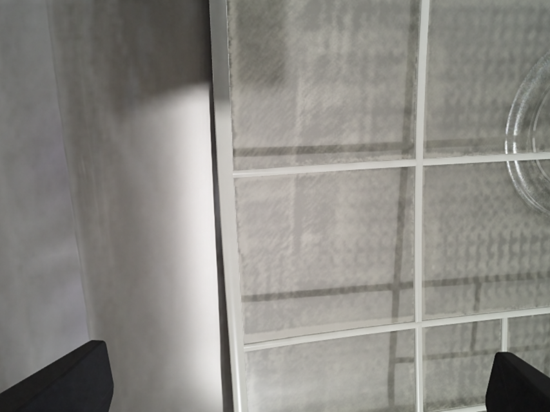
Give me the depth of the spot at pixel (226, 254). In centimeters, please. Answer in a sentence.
The z-distance from the camera to the spot at pixel (226, 254) is 24.9 cm.
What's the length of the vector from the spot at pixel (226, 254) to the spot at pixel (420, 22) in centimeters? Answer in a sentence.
As the crow flies, the spot at pixel (226, 254) to the spot at pixel (420, 22) is 14.2 cm.
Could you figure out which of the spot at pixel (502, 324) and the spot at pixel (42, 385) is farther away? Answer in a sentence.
For the spot at pixel (502, 324) versus the spot at pixel (42, 385), the deeper object is the spot at pixel (502, 324).
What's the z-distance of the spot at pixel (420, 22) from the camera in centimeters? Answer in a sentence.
The picture puts the spot at pixel (420, 22) at a depth of 24.4 cm.
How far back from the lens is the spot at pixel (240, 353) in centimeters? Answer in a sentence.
The spot at pixel (240, 353) sits 25.6 cm from the camera.
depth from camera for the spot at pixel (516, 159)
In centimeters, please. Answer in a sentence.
Seen from the camera, the spot at pixel (516, 159) lies at a depth of 26.7 cm.
